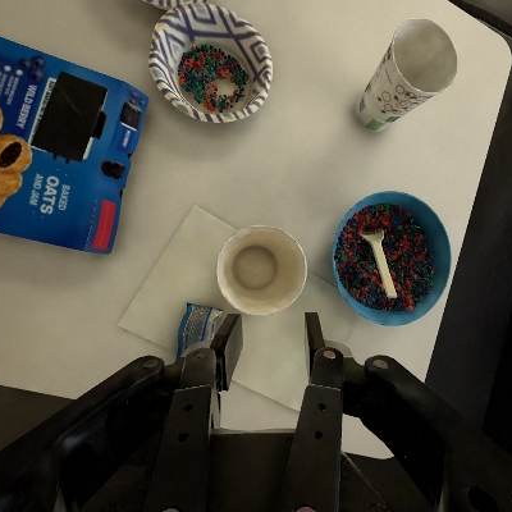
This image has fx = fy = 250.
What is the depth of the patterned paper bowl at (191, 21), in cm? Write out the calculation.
Actual span ≈ 14.7 cm
Opposite edges: (199, 120), (222, 7)
Apparent span = √((222 - 199)² + (120 - 7)²) = 115 px
Distance = focal length · actual span / apparent span = 250 · 14.7 / 115 = 32.0 cm
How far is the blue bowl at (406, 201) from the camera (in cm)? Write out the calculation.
Actual span ≈ 17.6 cm
Opposite edges: (362, 316), (420, 199)
Apparent span = √((420 - 362)² + (316 - 199)²) = 131 px
Distance = focal length · actual span / apparent span = 250 · 17.6 / 131 = 33.6 cm
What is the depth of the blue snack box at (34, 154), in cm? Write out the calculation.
Actual span ≈ 19.5 cm
Opposite edges: (8, 234), (66, 61)
Apparent span = √((66 - 8)² + (234 - 61)²) = 182 px
Distance = focal length · actual span / apparent span = 250 · 19.5 / 182 = 26.8 cm
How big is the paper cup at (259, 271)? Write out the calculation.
Actual span ≈ 8.8 cm
Opposite edges: (229, 302), (293, 238)
Apparent span = √((293 - 229)² + (302 - 238)²) = 91 px
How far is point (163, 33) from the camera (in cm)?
30.2
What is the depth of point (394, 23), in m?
0.410
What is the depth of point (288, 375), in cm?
36.0
